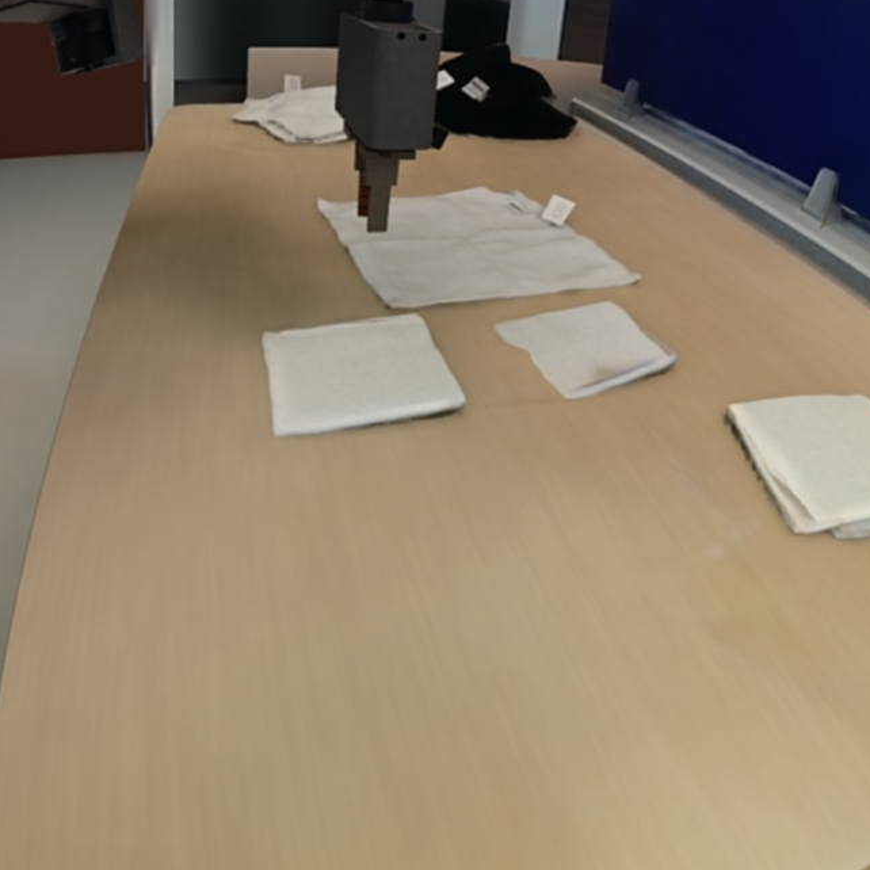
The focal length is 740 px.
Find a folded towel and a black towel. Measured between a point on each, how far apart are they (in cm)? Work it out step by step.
Folded towel: at (358, 361), depth ≈ 59.5 cm
Black towel: at (485, 102), depth ≈ 134.2 cm
Difference in the image plane ≈ 50.2 cm
Depth difference = 134.2 − 59.5 = 74.7 cm
Distance = √(difference in the image plane² + depth difference²) = √(50.2² + 74.7²) = 90.0 cm
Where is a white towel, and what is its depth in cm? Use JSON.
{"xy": [506, 236], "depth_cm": 88.4}
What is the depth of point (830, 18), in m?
0.860
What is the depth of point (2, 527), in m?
1.295
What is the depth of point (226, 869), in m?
0.246
